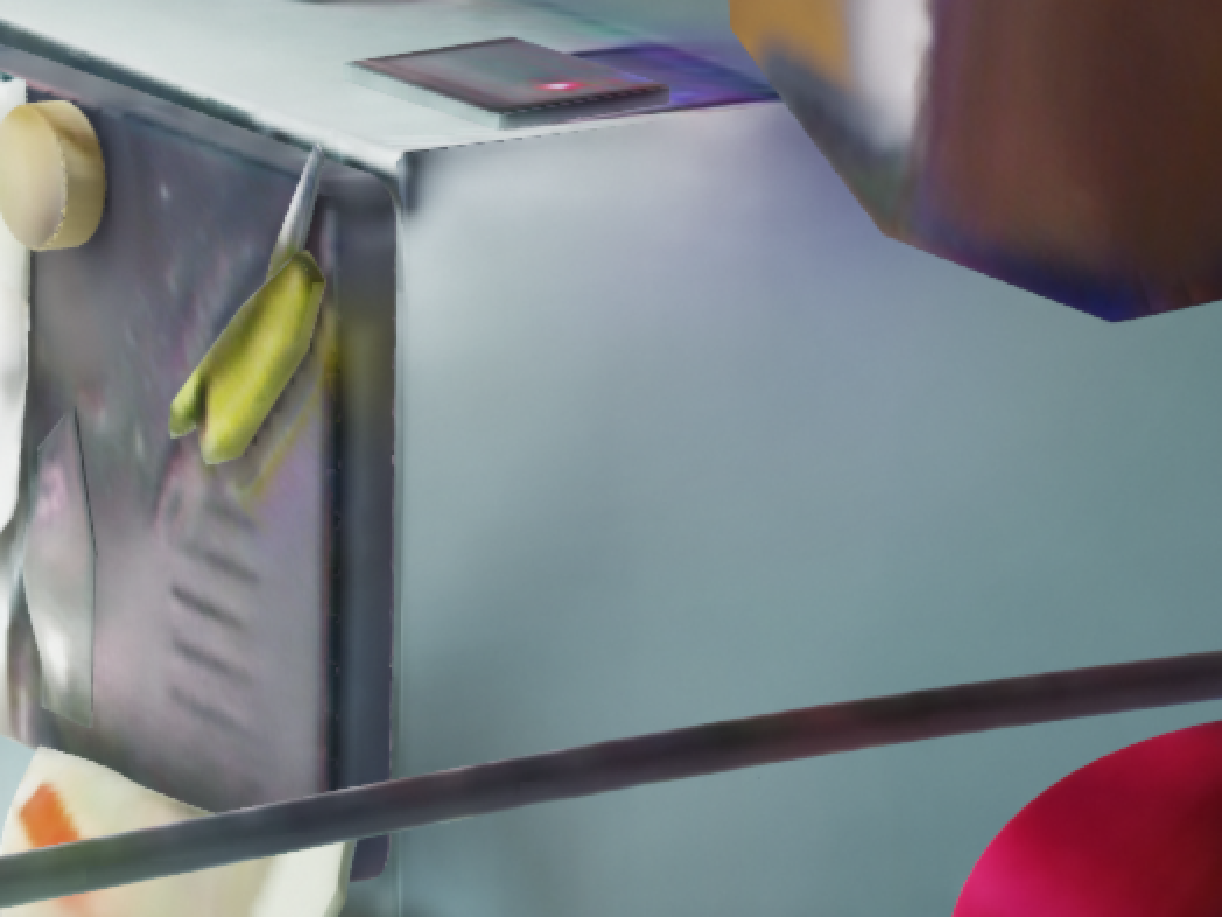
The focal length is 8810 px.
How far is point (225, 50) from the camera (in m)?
3.615
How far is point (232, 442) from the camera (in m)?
3.459
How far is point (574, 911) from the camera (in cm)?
351.4
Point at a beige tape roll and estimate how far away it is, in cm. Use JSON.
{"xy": [50, 197], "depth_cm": 354.4}
